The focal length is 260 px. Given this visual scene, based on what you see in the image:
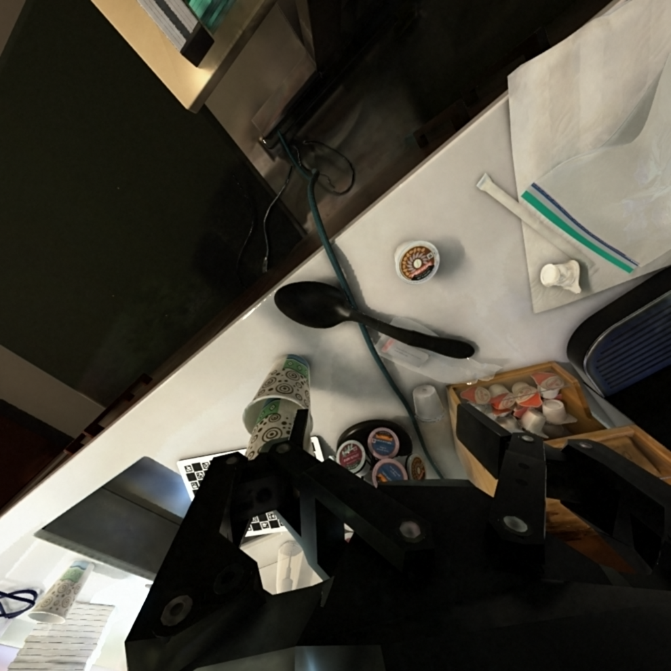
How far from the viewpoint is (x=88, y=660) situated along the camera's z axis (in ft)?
2.730

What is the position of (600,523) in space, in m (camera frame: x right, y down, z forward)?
(0.094, 0.067, 0.093)

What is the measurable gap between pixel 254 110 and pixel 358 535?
126.5cm

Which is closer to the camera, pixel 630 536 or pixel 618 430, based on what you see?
pixel 630 536

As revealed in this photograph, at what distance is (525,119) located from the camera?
0.886 ft

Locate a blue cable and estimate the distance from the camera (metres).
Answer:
(316, 212), 0.331 metres

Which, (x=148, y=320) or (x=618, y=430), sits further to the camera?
(x=148, y=320)

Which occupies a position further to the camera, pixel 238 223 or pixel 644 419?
pixel 238 223

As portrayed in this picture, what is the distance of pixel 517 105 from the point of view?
0.864 ft

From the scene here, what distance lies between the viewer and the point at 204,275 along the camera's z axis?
4.009 feet

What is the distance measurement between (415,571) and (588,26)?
43.2cm

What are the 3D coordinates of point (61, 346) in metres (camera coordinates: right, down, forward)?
(-1.475, 0.058, 1.413)

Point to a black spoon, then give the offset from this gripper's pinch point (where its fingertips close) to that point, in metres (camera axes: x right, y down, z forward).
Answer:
(316, 298), offset (-0.054, -0.100, 0.197)

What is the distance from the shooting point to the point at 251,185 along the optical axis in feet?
3.426

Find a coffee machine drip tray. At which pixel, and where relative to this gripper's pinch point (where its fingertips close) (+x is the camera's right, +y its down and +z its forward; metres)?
(640, 345), offset (0.385, -0.036, 0.189)

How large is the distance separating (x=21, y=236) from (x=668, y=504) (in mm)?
1872

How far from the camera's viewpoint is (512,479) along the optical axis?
0.078m

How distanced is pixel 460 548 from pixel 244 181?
1.242m

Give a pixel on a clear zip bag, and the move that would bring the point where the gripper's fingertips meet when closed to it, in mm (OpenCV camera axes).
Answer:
(603, 201), offset (261, -193, 116)

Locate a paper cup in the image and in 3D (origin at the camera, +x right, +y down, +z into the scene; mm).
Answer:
(71, 587), at (-716, 684, 712)

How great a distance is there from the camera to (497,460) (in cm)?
11.7

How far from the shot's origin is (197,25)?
29.3cm
